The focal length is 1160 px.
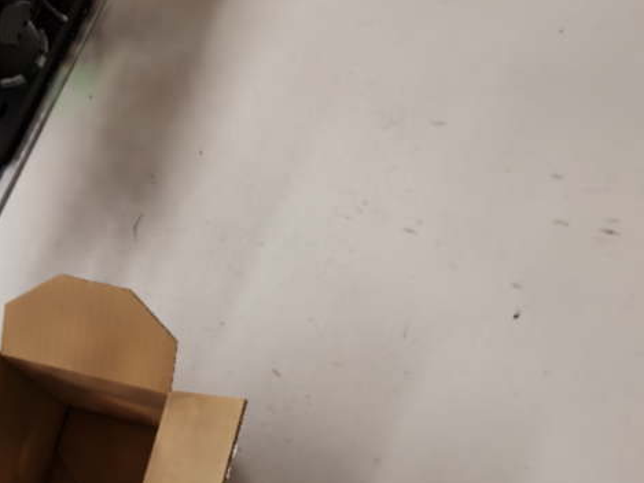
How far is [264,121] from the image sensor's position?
100.8 cm

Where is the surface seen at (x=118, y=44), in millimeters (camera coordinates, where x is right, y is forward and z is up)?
(-184, 1053, 178)

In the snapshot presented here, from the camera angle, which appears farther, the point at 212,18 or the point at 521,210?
the point at 212,18

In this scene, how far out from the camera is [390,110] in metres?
0.998

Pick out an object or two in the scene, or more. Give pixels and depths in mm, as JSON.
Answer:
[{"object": "brown cardboard box", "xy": [67, 443], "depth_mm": 912}]

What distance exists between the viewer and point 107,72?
1044 mm

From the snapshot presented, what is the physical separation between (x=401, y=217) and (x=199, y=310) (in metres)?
0.182

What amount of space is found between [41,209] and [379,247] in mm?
296

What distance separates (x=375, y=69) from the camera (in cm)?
101.4

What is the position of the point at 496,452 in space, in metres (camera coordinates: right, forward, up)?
(0.130, 0.883, -0.159)

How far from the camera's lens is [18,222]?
0.999 meters

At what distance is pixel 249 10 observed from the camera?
41.34 inches

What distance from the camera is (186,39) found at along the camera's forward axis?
1.047 m

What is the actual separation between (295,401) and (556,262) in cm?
23.1

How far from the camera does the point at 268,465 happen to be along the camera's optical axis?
0.898 m

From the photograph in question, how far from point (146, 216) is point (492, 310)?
299 mm
